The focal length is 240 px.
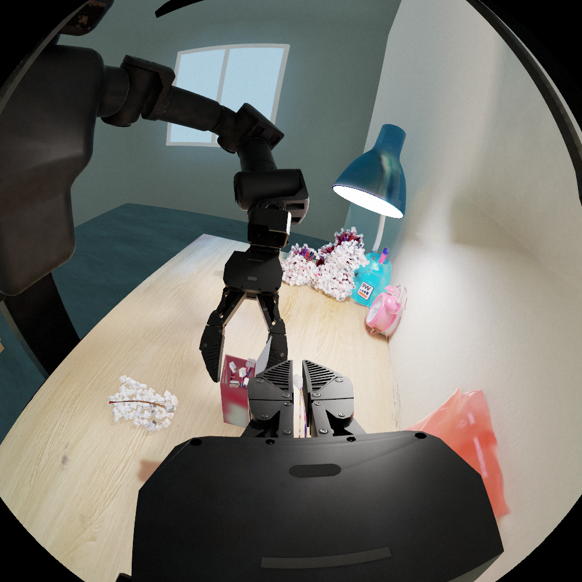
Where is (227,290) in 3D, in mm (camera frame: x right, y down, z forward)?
(-89, -1, 334)

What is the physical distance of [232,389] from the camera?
251 millimetres

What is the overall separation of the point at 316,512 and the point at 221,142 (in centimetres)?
67.0

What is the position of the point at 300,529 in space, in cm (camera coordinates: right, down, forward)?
(0.2, 4.5, 3.0)

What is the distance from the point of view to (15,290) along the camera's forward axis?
7.67 inches

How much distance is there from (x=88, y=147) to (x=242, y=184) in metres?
0.272

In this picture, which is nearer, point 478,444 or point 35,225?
point 478,444

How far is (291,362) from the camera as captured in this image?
0.191 meters

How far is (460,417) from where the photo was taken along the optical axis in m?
0.182

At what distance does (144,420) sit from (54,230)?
1.055 ft

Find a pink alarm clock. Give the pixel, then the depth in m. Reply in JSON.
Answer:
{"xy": [385, 306], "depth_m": 0.474}

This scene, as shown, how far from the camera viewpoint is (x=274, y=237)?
32.2cm

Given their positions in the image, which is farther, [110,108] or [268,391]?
[110,108]

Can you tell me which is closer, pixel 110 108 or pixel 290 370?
pixel 290 370

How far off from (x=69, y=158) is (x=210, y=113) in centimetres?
33.7

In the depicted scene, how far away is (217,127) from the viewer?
0.483 metres

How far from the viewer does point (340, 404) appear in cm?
11.7

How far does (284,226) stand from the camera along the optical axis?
10.38 inches
